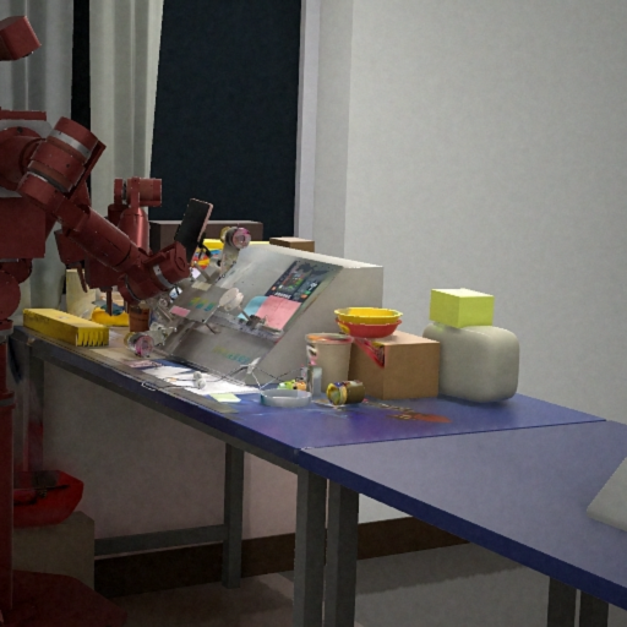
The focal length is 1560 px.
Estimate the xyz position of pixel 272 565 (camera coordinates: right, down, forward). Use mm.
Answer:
(-118, 725, 4500)

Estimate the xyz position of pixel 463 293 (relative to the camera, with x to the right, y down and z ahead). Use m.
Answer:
(0.308, -0.042, 3.209)

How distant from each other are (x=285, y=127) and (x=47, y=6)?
0.94 metres

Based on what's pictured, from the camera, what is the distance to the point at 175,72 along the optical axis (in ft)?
14.32

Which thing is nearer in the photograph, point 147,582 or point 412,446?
point 412,446

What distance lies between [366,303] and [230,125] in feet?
4.18

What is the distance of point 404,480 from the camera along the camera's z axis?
97.73 inches

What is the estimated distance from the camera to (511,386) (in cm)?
313.8

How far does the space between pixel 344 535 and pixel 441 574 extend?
194.4 centimetres

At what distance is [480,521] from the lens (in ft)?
7.40

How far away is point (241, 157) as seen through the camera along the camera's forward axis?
4.51 metres

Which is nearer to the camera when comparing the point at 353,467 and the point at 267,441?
the point at 353,467

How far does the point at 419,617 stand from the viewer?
415.9 cm

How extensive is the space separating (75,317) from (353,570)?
4.563 feet

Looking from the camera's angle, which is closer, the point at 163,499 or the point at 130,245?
the point at 130,245

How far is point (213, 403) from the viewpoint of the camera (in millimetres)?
3049

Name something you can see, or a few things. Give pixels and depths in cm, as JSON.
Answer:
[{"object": "white round bowl", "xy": [272, 398], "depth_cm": 304.3}, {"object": "long yellow block", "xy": [36, 319], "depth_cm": 387.0}, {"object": "phone", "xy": [186, 238], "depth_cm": 376.0}, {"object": "lime green box", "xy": [452, 306], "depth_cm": 317.7}]

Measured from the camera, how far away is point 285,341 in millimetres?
3283
